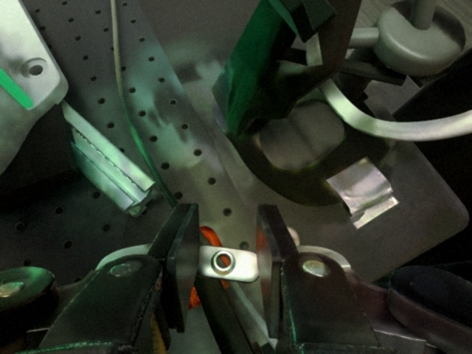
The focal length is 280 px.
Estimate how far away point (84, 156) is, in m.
0.17
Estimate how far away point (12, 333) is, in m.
0.04
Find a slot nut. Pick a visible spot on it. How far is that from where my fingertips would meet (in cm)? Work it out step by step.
Where the fingertips would meet: pixel (226, 229), depth ≈ 10.0 cm
Slot nut: pixel (208, 256), depth ≈ 9.9 cm
Forward = object depth − fingertip depth = 9.9 − 10.0 = -0.1 cm
Right of the fingertips ≈ -0.7 cm
Down from the fingertips ≈ 1.0 cm
Total distance = √(forward² + right² + down²) = √((-0.1)² + (-0.7)² + 1.0²) = 1.2 cm
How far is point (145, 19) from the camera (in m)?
0.26
